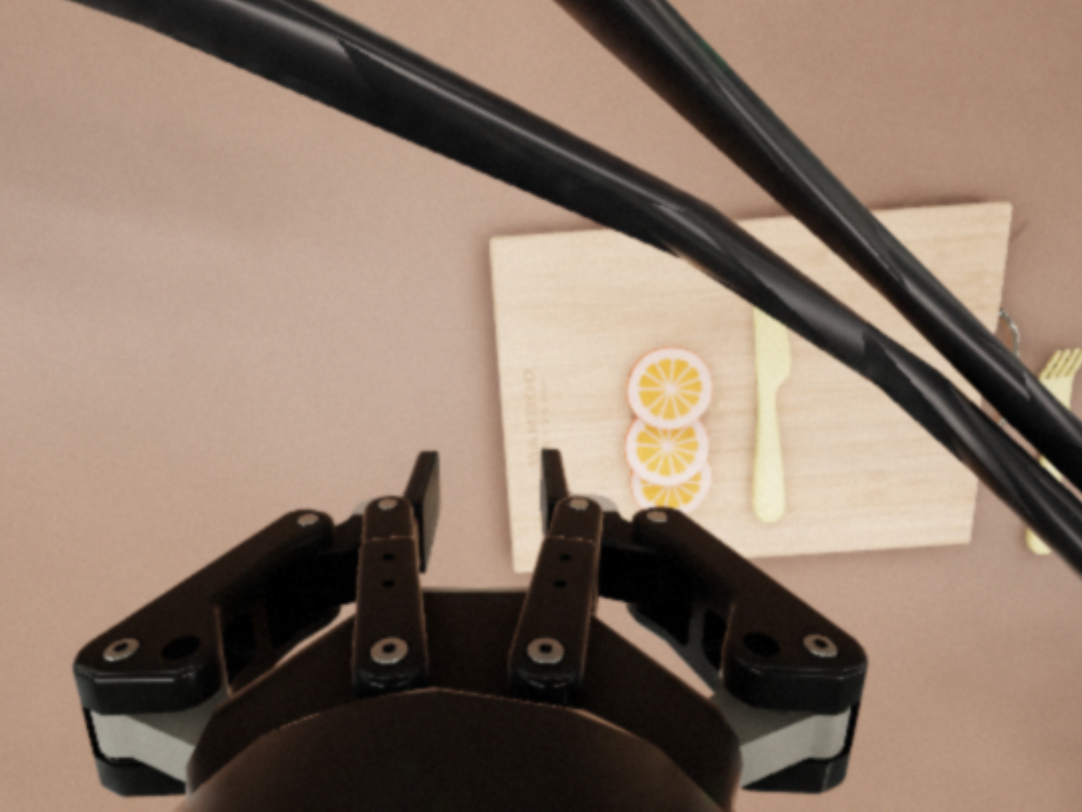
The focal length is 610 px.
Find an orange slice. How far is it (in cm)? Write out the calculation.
Location: (645, 498)
Edge pixels: (632, 494), (711, 486)
Apparent size = √((711 - 632)² + (494 - 486)²) = 79 px
True size ≈ 5.4 cm
Distance = focal length · true size / apparent size = 610 · 5.4 / 79 = 41.7 cm
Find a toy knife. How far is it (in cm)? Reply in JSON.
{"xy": [778, 351], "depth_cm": 40.0}
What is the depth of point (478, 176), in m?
0.394
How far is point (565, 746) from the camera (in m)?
0.061
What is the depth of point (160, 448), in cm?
43.7
